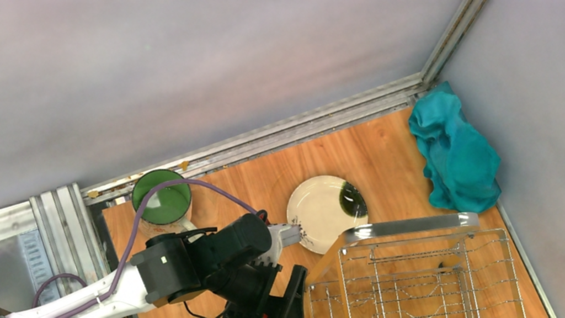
Operator: How far off is the teal cloth @ (447, 165) from whoever took this picture? Measure in centimetres. No need to be exact. Write numbers in words.
Robot: One hundred sixty-one centimetres.
Operator: How far off is the silver metal dish rack @ (368, 232) from whoever took this picture? Measure in centimetres. No need to be exact. Write numbers in words.
Robot: One hundred twenty-two centimetres.
Operator: How far off is the spot at pixel (495, 146) from whoever took this picture? Measure in centimetres. No need to be exact. Write numbers in words.
Robot: One hundred sixty-seven centimetres.
